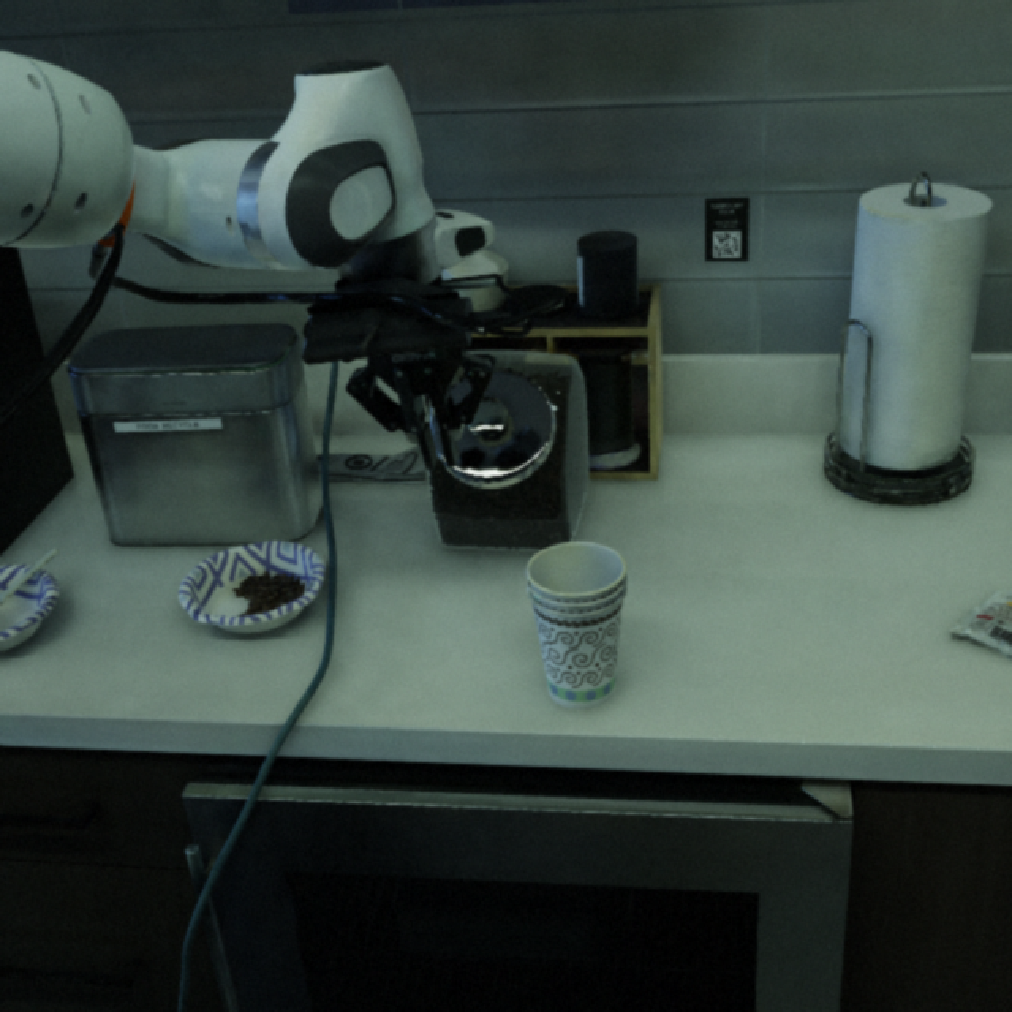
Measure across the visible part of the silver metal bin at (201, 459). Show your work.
Actual span ≈ 24.7 cm
Opposite edges: (85, 443), (312, 428)
Span in the image = √((312 - 85)² + (443 - 428)²) = 227 px
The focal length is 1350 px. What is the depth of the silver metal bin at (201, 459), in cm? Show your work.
Distance from the camera = focal length × actual span / span in the image = 1350 × 24.7 / 227 = 146.9 cm
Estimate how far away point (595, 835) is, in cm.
119.5
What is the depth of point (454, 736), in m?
1.213
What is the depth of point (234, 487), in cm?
148.5
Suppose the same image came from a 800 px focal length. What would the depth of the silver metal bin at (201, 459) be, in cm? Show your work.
Distance from the camera = focal length × actual span / span in the image = 800 × 24.7 / 227 = 87.0 cm
